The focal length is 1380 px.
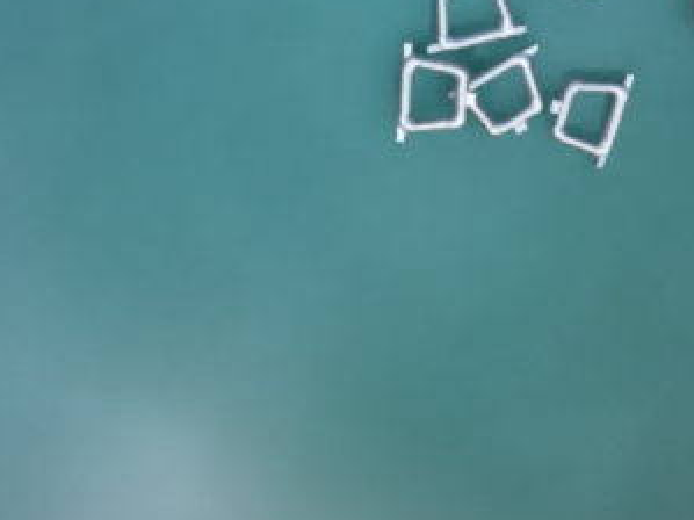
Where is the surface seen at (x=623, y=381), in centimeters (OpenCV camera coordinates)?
(3.8, 1.7, 19.2)

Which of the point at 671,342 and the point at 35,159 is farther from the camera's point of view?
the point at 671,342

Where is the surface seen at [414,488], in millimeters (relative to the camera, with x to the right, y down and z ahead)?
(9, 32, 192)

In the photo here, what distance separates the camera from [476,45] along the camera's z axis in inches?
6.81

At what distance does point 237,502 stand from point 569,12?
7.8 cm

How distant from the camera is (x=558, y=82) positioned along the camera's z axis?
0.579 ft

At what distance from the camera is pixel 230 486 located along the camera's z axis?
18.8 centimetres

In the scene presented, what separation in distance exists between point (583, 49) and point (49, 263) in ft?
0.238

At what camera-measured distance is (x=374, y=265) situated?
181 millimetres

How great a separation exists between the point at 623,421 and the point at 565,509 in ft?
0.050

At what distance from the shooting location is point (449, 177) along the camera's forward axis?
178 millimetres

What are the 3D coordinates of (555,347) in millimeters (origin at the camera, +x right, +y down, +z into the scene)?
(28, 12, 189)

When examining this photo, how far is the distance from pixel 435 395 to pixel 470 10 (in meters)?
0.052

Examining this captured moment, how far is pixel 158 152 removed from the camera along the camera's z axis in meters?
0.170

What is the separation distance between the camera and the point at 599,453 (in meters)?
0.196

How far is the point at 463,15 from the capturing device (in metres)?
0.172

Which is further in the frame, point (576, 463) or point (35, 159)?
point (576, 463)

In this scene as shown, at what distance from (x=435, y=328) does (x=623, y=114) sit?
0.037 m

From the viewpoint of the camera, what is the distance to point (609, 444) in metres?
0.195

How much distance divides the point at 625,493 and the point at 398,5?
0.254 ft
